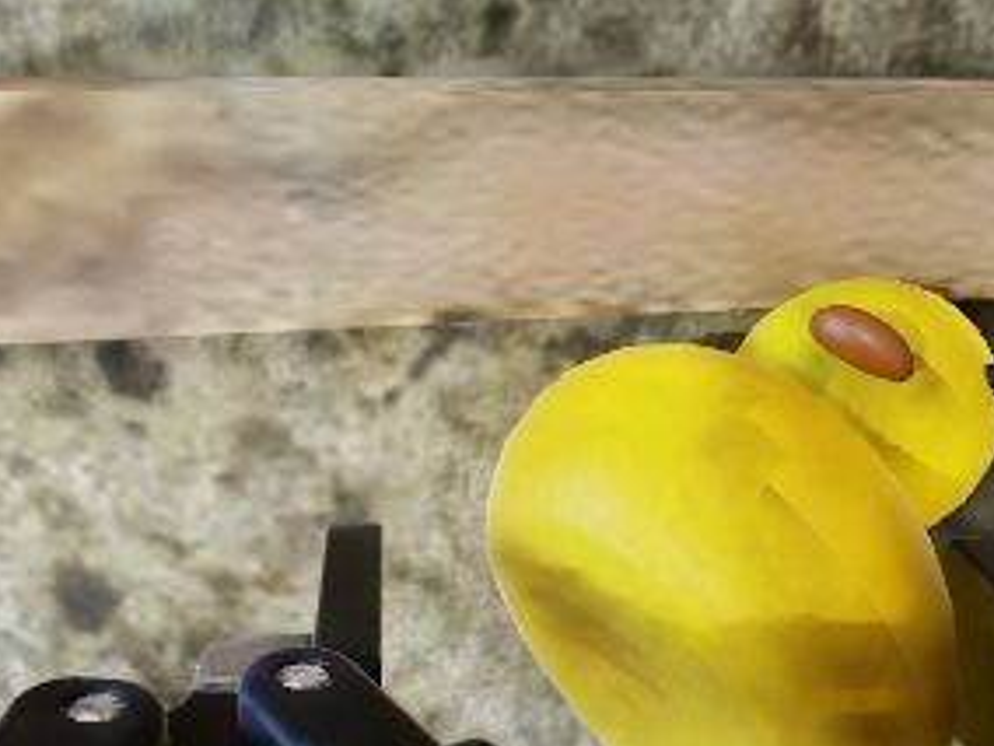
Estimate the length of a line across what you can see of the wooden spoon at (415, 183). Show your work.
Actual size ≈ 3.1 cm
Opposite edges: (414, 77), (417, 325)
Apparent size = √((417 − 414)² + (325 − 77)²) = 248 px
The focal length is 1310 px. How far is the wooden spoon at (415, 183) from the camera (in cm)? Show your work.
Distance = focal length × actual size ÷ apparent size = 1310 × 3.1 ÷ 248 = 16.4 cm
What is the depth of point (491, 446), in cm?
18.8
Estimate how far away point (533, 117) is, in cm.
15.6
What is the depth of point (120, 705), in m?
0.116
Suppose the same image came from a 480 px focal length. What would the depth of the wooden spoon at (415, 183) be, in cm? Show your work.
Distance = focal length × actual size ÷ apparent size = 480 × 3.1 ÷ 248 = 6.0 cm
